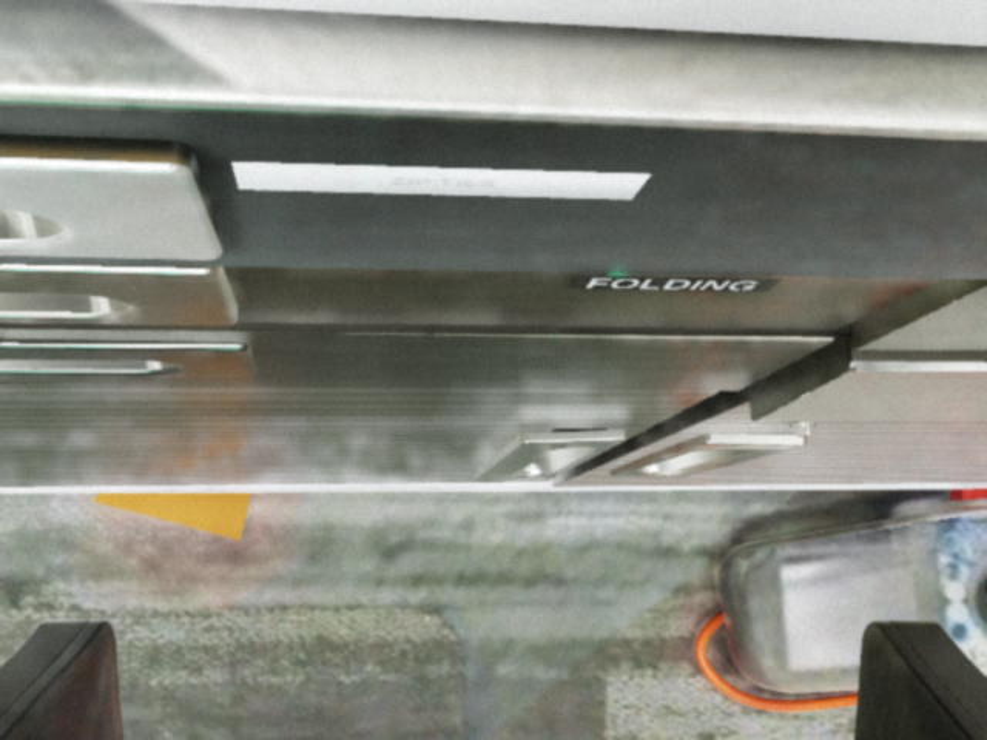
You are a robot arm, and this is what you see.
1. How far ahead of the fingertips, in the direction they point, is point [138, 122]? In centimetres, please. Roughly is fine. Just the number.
3
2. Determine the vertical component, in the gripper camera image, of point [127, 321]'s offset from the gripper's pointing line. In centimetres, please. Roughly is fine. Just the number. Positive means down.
-1
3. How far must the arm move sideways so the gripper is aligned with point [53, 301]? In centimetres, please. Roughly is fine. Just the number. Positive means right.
-12
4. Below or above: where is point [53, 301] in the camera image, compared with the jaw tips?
above
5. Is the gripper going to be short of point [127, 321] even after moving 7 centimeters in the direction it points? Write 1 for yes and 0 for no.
1
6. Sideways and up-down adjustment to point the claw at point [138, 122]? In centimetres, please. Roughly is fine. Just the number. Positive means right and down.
[-5, -6]
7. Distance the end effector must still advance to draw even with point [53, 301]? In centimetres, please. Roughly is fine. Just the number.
16
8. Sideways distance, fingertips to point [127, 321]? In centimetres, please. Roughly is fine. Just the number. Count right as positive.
-10
